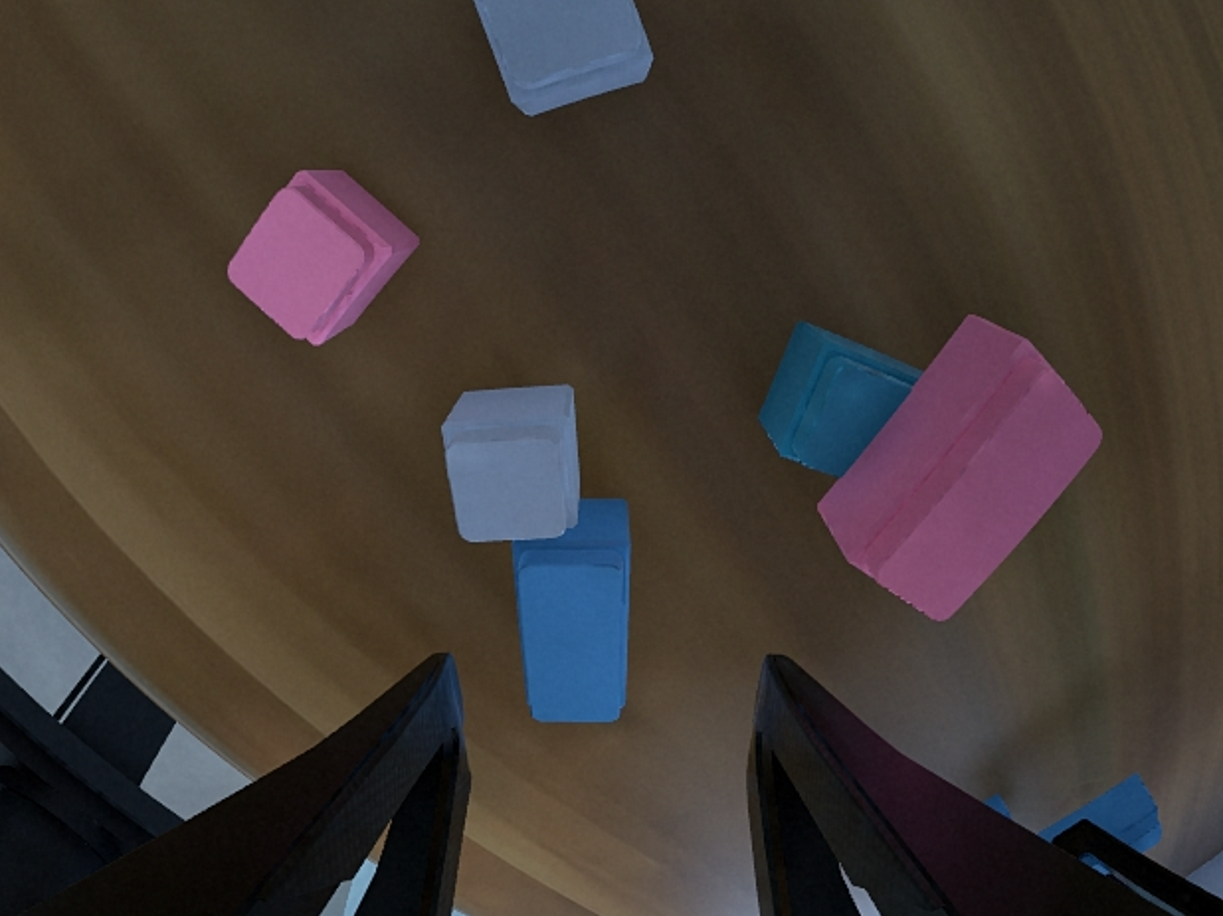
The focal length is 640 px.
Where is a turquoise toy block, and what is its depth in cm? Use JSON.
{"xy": [834, 418], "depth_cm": 9.1}
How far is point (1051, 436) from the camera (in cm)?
7.0
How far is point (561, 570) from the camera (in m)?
0.103
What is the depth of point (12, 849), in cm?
13.1
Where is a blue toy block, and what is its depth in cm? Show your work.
Location: (578, 600)
Opposite edges: (518, 610), (629, 610)
Size in the image = 629 - 518 = 111 px
Actual size ≈ 2.0 cm
Depth = focal length * actual size / size in the image = 640 * 2.0 / 111 = 11.5 cm
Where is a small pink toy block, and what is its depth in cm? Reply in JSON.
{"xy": [337, 222], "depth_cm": 7.6}
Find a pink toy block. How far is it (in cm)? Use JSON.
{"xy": [950, 454], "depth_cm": 7.6}
